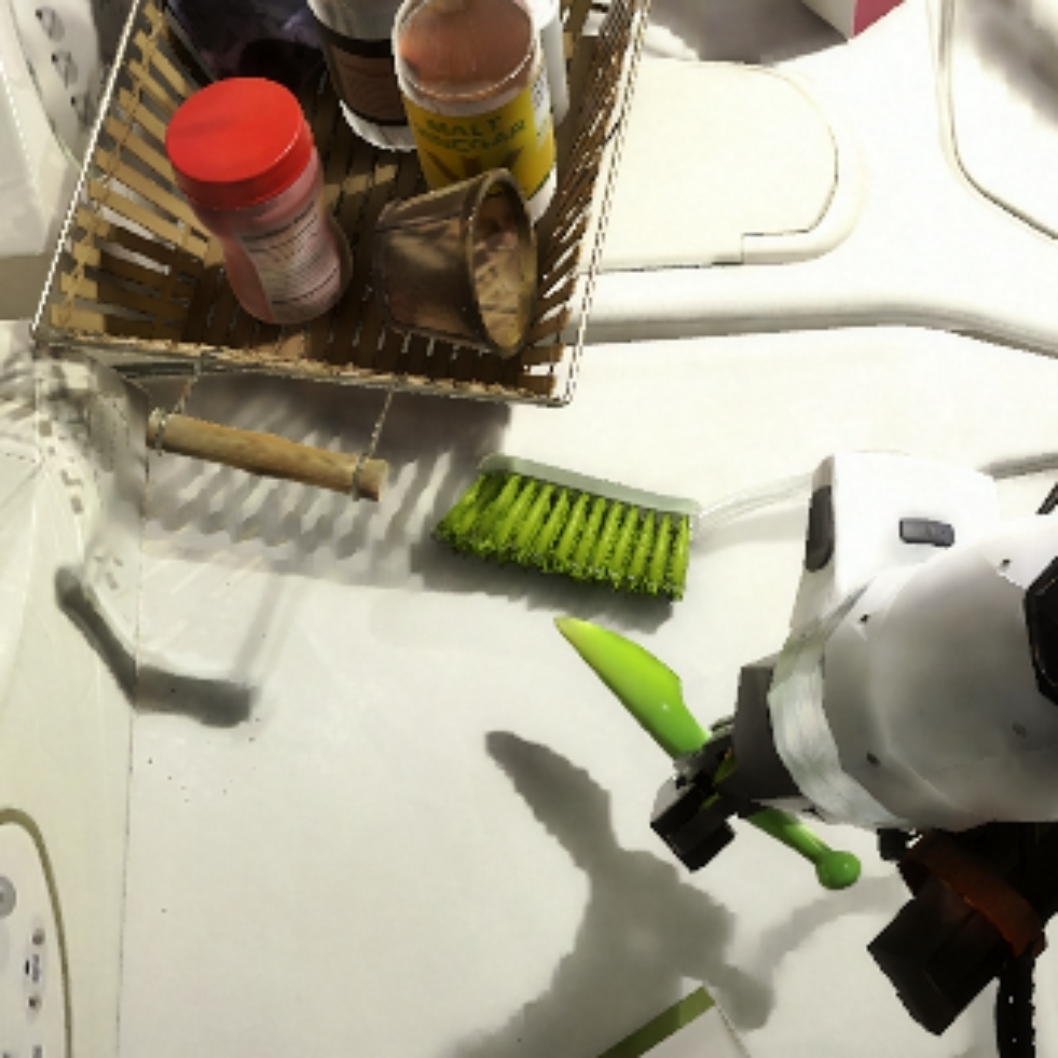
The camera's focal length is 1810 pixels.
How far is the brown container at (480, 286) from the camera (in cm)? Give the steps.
True span ≈ 7.5 cm
Edges: (454, 185), (454, 342)
Apparent span = 342 − 185 = 157 px
Distance = focal length × true span / apparent span = 1810 × 7.5 / 157 = 86.5 cm
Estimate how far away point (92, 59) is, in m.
0.965
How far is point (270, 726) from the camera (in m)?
0.898
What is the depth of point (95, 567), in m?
0.900
